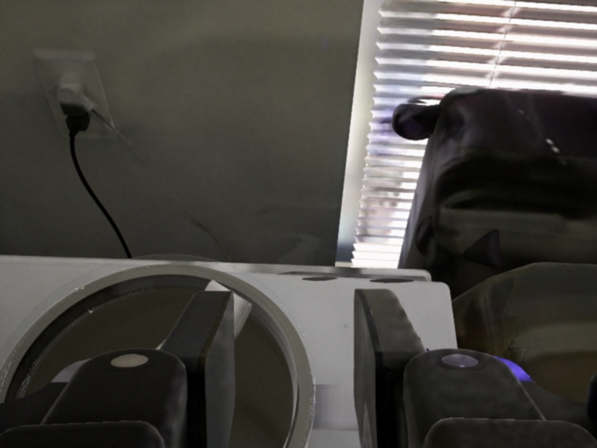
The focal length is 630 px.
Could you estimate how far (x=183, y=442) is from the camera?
75 mm

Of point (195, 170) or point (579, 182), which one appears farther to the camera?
point (195, 170)

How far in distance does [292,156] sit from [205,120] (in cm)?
11.9

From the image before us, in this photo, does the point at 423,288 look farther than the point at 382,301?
Yes

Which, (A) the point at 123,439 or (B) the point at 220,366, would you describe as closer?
(A) the point at 123,439

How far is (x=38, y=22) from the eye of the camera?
663mm

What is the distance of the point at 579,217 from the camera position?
1.959 ft

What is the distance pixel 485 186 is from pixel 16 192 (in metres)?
0.636

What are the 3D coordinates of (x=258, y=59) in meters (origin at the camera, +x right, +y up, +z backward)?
(-0.044, 0.180, -0.686)

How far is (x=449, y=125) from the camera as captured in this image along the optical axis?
695 mm

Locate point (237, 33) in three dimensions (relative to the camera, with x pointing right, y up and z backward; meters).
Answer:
(-0.064, 0.201, -0.662)

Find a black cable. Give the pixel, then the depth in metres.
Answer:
[83, 181], 0.772 metres

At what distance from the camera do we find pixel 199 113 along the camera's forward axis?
750 mm

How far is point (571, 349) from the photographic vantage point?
1.134ft

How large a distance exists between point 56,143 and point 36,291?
537 millimetres

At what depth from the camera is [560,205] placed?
0.605 meters

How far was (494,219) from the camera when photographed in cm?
60.0

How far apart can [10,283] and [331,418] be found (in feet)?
0.681
